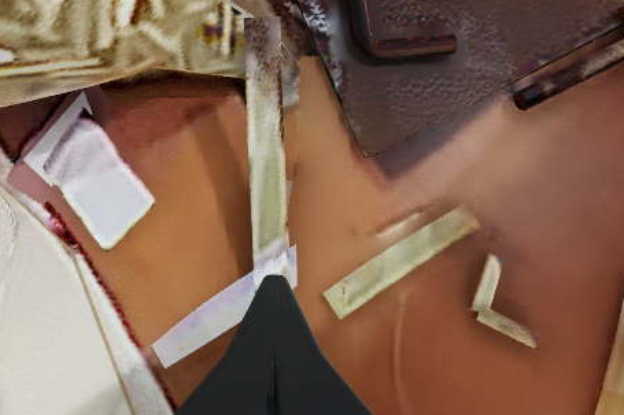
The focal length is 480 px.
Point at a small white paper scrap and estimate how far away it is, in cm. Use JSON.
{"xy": [120, 191], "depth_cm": 13.8}
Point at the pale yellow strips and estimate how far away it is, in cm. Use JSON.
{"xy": [257, 58], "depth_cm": 11.3}
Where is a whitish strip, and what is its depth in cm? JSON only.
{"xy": [168, 345], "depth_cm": 12.8}
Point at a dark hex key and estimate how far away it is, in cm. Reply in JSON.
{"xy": [358, 4], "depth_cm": 14.3}
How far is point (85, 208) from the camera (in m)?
0.137
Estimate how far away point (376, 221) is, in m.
0.138
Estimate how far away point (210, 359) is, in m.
0.129
